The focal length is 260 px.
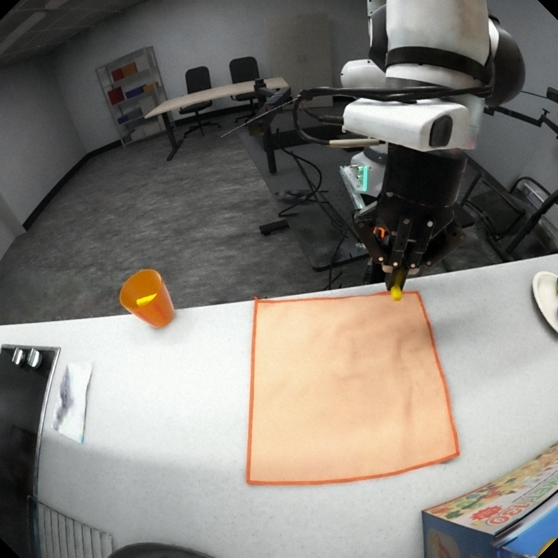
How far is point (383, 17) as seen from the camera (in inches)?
5.35

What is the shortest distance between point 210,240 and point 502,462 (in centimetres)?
197.0

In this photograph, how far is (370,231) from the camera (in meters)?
0.246

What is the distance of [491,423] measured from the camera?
0.245 meters

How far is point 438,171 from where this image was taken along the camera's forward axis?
0.170 metres

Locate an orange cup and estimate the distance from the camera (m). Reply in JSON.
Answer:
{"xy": [162, 310], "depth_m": 0.384}

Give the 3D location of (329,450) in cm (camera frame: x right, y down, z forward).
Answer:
(6.3, 21.2, 27.1)

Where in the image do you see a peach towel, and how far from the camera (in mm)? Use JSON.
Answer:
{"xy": [378, 360], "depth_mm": 338}

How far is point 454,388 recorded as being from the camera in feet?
0.958

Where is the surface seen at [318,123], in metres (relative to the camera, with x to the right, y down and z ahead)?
(0.194, -0.762, 1.125)

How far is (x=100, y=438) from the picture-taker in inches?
11.41

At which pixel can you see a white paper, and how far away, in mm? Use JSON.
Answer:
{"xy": [72, 404], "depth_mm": 322}

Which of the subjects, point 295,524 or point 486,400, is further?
point 486,400

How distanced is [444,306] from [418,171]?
0.291m

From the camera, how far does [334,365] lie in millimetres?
343

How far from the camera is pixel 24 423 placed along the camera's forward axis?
286 millimetres

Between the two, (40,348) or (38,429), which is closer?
(38,429)

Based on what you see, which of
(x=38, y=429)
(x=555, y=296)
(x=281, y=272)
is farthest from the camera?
(x=281, y=272)

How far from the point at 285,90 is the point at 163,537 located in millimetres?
852

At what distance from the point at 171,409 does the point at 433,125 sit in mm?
425
